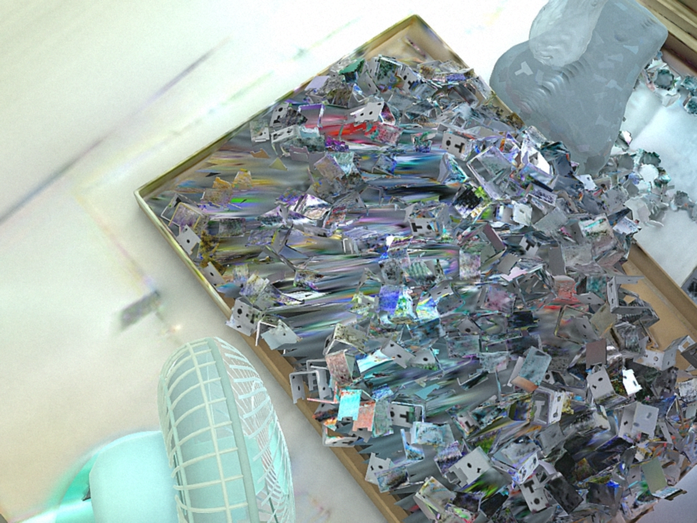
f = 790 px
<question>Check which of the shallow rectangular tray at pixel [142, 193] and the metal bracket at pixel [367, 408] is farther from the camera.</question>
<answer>The farther one is the shallow rectangular tray.</answer>
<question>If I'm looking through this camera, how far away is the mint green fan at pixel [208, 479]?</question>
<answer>0.541 m from the camera.</answer>
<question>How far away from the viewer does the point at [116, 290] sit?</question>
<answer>The camera is 0.909 m from the point at [116, 290].</answer>
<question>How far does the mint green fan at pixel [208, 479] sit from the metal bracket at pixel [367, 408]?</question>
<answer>0.275 m or so.</answer>
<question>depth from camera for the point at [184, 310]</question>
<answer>That's 0.905 m.</answer>
